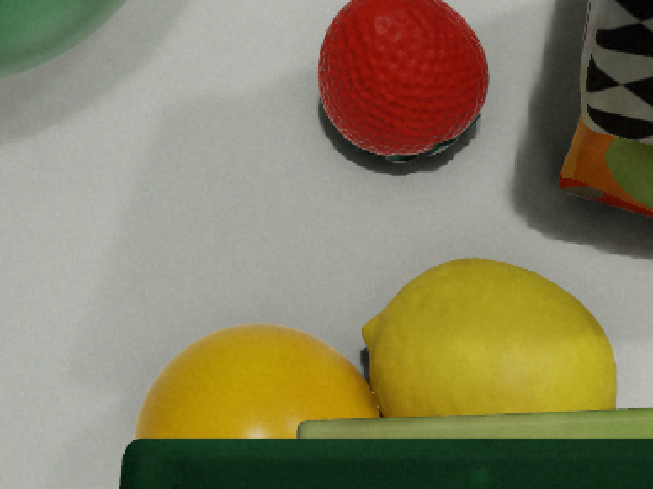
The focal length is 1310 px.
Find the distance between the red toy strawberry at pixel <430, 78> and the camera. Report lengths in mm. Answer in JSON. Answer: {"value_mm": 331}
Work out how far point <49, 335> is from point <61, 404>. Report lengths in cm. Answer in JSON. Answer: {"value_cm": 2.0}
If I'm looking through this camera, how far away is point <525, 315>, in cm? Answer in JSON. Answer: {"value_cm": 29.2}
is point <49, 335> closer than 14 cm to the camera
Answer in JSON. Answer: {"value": false}
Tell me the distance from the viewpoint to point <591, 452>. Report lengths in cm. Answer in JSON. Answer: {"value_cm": 9.7}
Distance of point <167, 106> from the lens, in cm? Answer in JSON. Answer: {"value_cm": 37.8}
